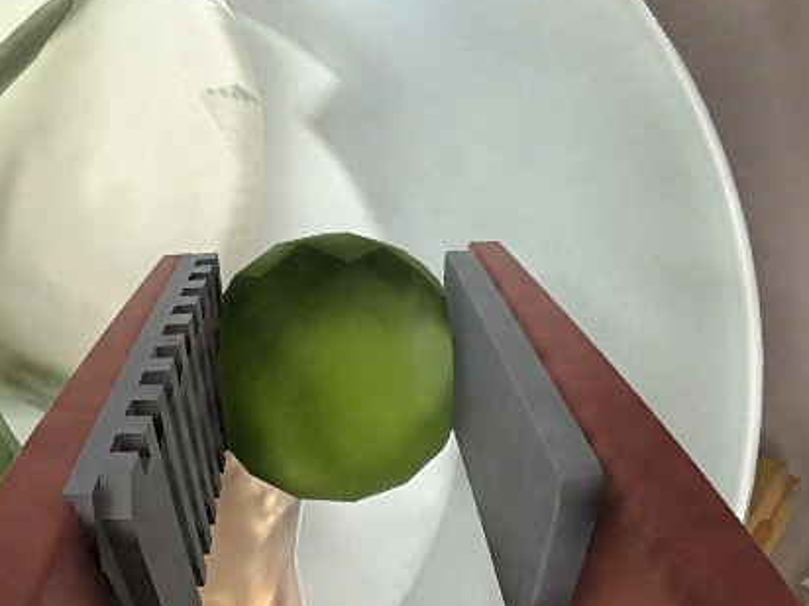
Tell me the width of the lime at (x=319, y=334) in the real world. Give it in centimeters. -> 2.5 cm.
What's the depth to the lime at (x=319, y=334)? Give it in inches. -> 2.5 in.
